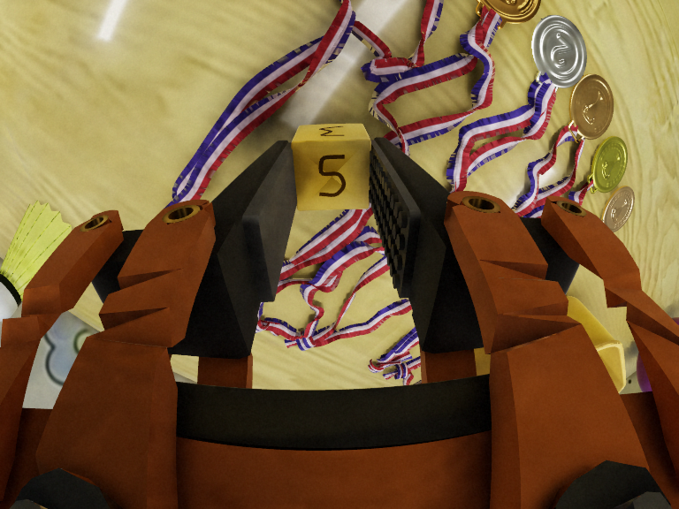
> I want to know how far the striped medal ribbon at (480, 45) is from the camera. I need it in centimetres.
About 9.0cm.
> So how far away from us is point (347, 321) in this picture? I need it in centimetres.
Close to 19.6cm.
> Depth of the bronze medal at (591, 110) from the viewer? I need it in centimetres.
I'd estimate 10.4cm.
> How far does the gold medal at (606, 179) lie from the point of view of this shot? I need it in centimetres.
The depth is 12.7cm.
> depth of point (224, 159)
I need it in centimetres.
Roughly 12.3cm from the viewpoint.
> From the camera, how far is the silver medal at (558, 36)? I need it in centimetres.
The depth is 8.5cm.
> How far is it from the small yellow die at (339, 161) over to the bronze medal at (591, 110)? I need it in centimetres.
Straight line: 14.1cm.
